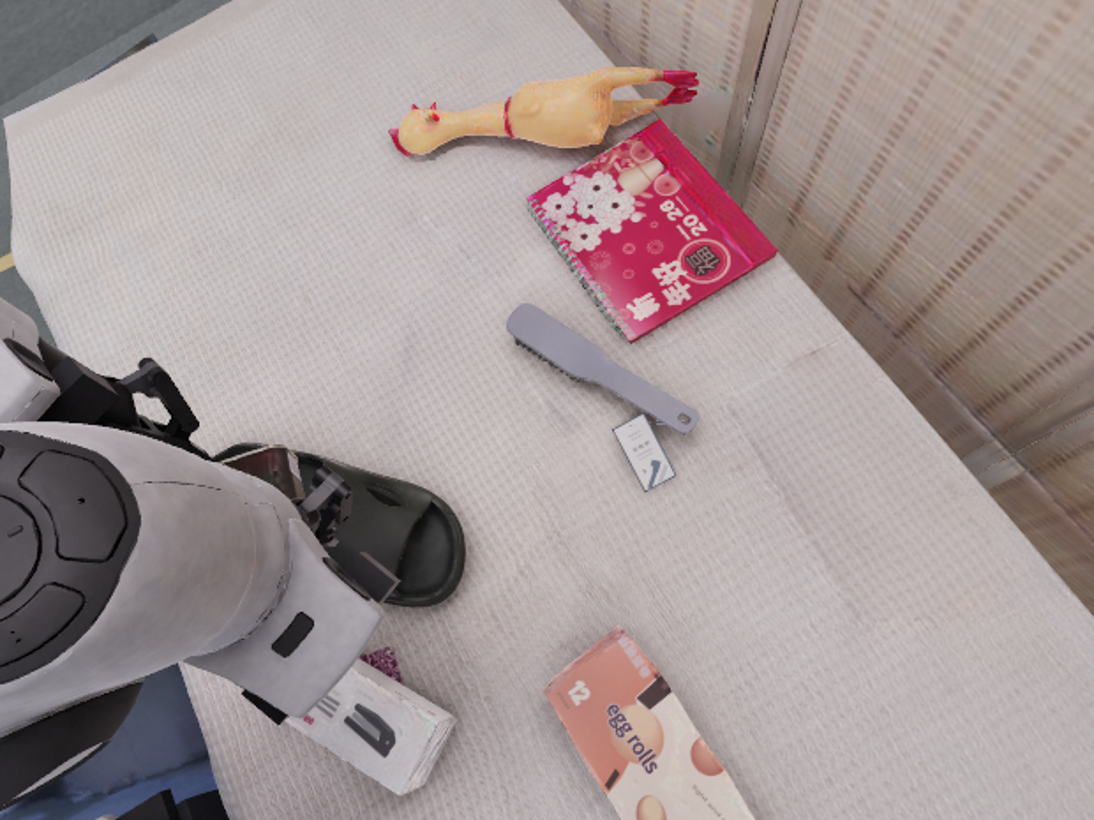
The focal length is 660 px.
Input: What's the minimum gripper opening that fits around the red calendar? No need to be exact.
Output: The red calendar: about 18 centimetres.
